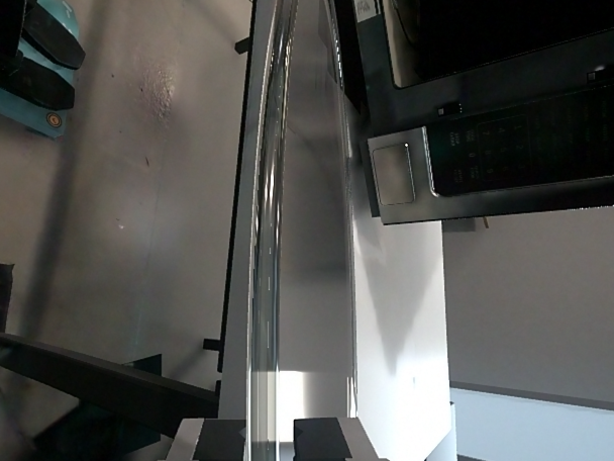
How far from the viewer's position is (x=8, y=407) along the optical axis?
69.9 centimetres

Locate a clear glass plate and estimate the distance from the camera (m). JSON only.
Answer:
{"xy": [299, 307], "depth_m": 0.107}

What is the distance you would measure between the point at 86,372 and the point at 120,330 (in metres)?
0.672

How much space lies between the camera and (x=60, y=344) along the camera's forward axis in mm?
804

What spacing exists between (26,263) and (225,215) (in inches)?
28.46

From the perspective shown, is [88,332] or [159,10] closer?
[88,332]

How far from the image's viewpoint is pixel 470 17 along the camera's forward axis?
2.427 feet

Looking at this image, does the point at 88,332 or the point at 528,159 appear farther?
the point at 88,332

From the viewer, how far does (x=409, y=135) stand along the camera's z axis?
0.399m

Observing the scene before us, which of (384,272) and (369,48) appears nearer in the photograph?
(369,48)

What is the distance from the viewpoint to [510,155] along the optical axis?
374 millimetres

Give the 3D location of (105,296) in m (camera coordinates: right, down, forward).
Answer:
(-0.545, 0.178, 0.918)

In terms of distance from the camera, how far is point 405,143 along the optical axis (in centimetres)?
40.3

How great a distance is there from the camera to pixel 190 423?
76mm

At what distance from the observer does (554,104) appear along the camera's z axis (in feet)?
1.152

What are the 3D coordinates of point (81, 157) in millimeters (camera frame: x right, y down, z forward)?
(-593, -190, 890)

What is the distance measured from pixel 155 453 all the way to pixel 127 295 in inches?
18.65

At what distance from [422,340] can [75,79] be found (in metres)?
1.033
